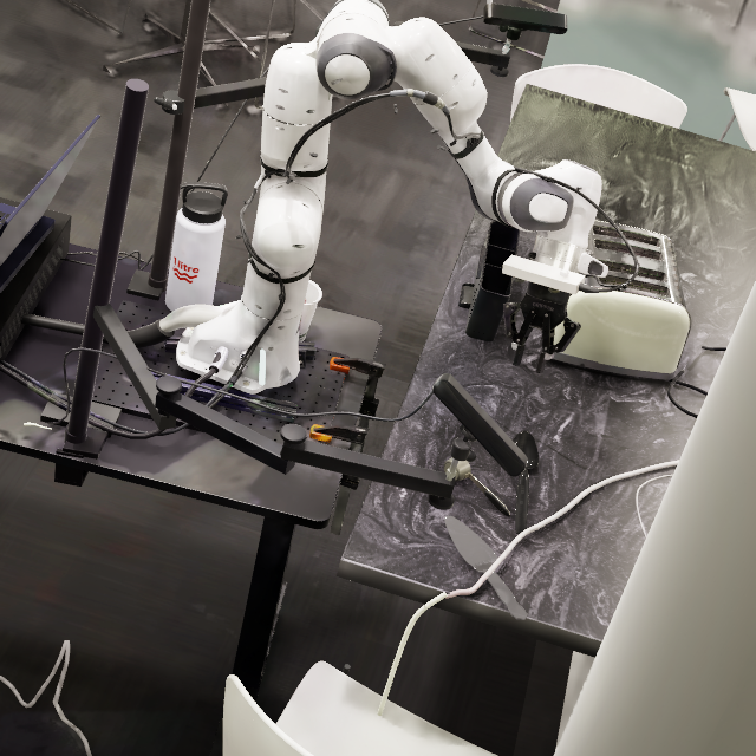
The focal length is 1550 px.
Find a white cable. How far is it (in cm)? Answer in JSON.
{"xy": [496, 562], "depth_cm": 246.0}
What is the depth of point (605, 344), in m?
2.919
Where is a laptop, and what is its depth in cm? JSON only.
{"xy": [31, 230], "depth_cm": 291.8}
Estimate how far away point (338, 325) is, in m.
3.063
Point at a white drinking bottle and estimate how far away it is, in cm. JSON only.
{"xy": [188, 254], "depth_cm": 289.4}
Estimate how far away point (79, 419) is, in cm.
260.0
